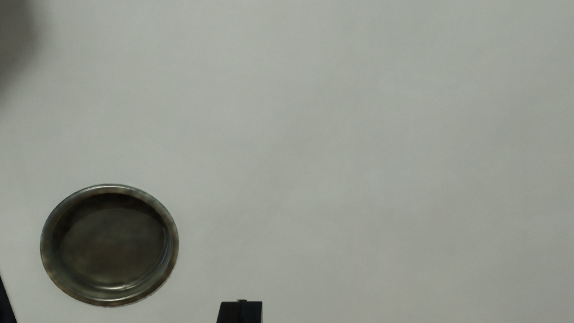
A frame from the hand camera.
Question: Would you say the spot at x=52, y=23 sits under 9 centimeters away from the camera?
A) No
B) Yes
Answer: A

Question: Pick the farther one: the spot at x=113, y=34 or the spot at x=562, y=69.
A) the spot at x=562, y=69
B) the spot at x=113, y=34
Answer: A

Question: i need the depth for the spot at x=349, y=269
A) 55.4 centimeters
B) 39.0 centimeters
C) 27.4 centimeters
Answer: C

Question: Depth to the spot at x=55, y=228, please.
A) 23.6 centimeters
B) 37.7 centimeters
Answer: A

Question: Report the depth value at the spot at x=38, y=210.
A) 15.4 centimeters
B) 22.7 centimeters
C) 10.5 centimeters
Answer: B

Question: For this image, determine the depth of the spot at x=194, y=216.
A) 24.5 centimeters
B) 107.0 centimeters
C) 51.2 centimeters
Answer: A

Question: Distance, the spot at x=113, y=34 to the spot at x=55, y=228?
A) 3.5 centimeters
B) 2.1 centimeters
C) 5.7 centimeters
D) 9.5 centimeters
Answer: D

